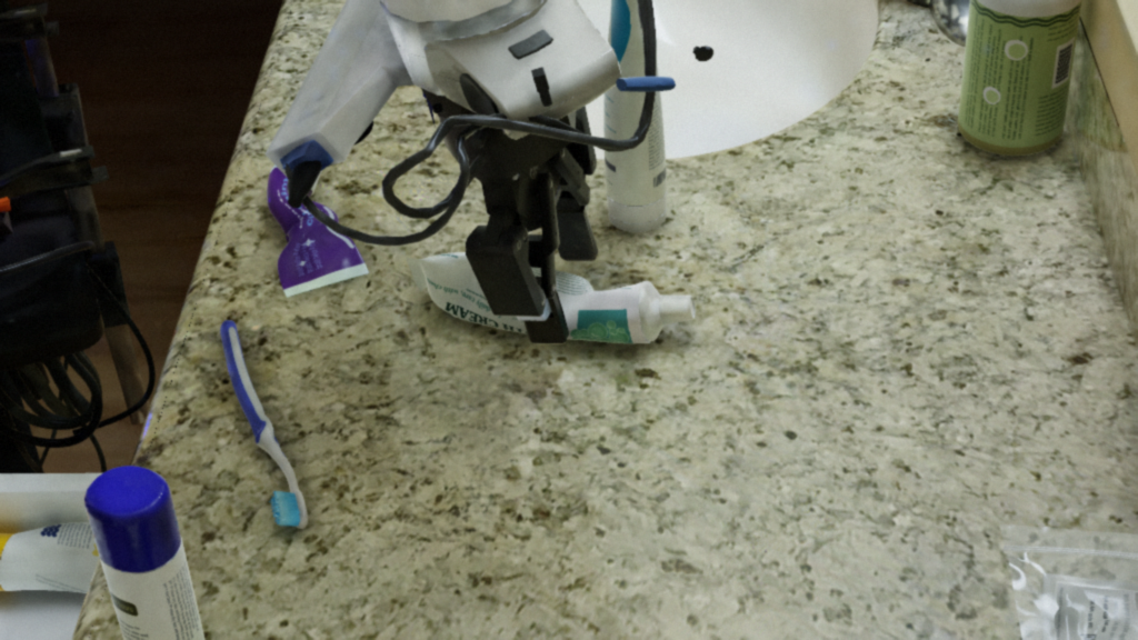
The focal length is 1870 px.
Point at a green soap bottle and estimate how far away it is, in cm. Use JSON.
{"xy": [1016, 48], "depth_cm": 114.3}
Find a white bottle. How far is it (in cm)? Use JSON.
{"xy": [168, 587], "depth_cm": 83.0}
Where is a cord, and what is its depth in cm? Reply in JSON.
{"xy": [63, 251], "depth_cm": 132.7}
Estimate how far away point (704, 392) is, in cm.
102.6
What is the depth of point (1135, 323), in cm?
104.2
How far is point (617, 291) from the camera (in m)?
1.046
